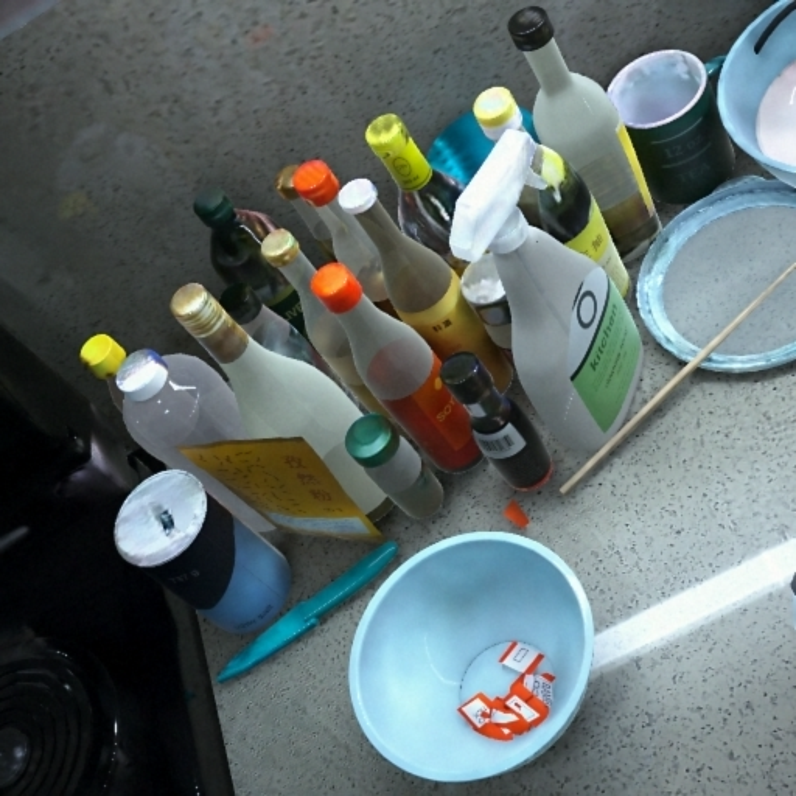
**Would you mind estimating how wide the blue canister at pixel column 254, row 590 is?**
About 81mm.

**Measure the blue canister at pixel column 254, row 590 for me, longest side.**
About 162mm.

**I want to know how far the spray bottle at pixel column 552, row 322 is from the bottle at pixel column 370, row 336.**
About 134mm.

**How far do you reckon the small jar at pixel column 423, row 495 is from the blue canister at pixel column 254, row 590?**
About 161mm.

